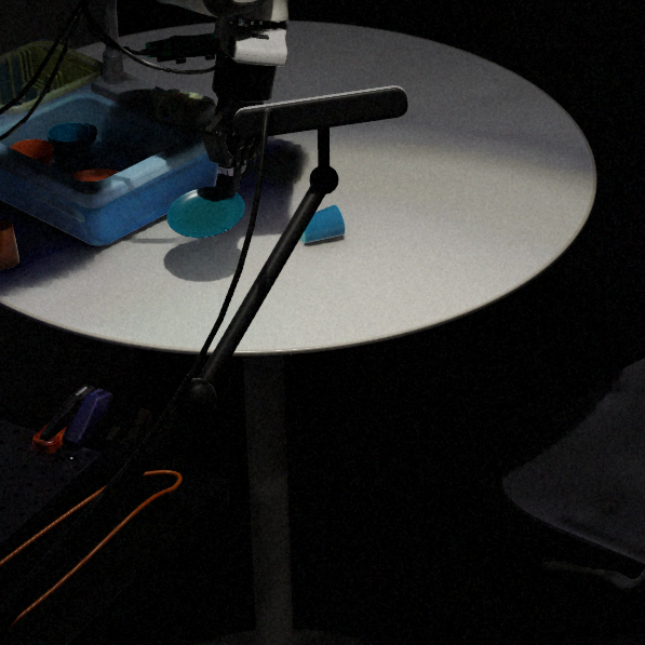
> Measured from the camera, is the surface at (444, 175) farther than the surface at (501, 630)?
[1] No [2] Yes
[1]
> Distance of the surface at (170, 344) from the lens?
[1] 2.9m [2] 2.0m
[1]
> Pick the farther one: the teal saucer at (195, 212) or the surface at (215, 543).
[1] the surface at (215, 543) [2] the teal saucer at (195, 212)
[1]
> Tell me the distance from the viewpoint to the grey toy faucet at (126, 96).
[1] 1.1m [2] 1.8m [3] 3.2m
[3]
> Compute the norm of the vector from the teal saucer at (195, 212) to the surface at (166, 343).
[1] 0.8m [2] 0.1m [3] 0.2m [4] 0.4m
[3]
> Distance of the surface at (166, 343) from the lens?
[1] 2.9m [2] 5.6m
[1]
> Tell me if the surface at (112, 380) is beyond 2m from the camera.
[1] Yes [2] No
[1]
